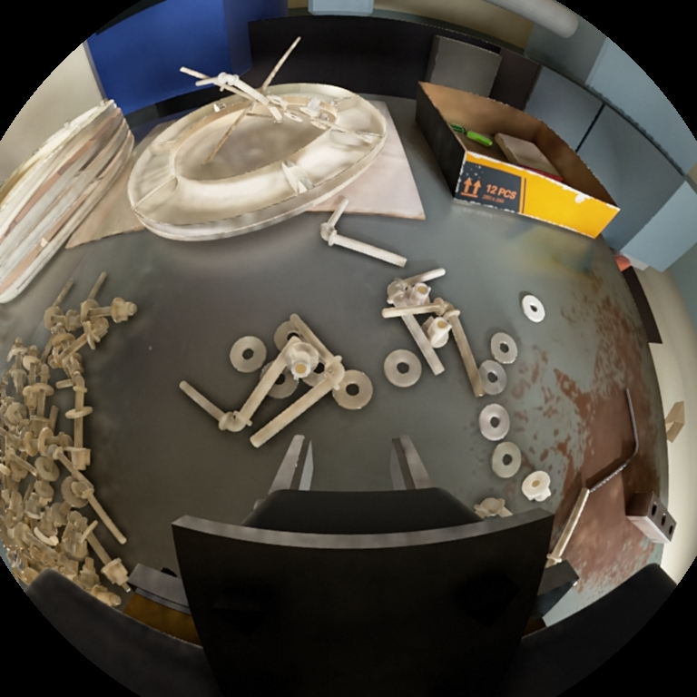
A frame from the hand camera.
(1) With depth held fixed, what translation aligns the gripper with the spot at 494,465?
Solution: 0.110 m right / 0.053 m down
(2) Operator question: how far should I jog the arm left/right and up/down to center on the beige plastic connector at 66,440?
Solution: 0.259 m left / 0.042 m down
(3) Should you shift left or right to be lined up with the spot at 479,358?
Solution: Right
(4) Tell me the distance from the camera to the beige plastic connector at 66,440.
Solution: 0.152 m
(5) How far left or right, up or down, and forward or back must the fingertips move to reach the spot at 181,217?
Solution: 0.184 m left / 0.161 m up / 0.161 m forward
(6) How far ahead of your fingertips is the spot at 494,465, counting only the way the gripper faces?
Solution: 0.051 m
